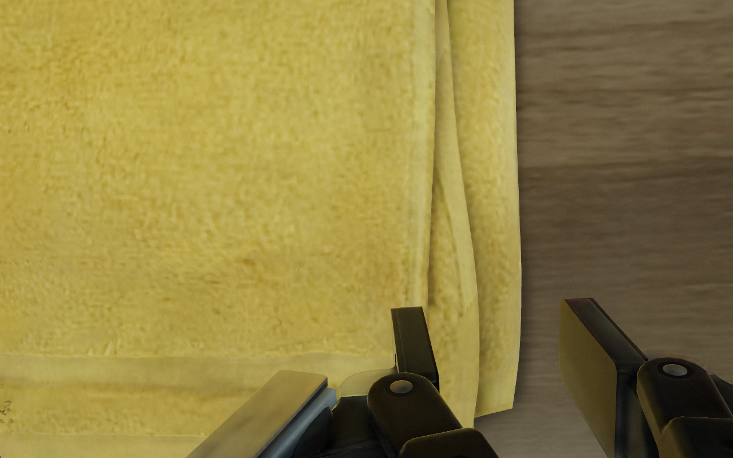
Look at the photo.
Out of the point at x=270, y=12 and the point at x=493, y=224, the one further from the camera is the point at x=493, y=224.
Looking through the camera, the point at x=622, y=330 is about 0.237 meters away.
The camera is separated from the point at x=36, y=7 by 0.208 meters.
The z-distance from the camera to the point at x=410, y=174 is 0.211 meters.
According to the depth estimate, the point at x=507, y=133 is 0.219 meters from the camera.
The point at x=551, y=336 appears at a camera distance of 0.240 meters.
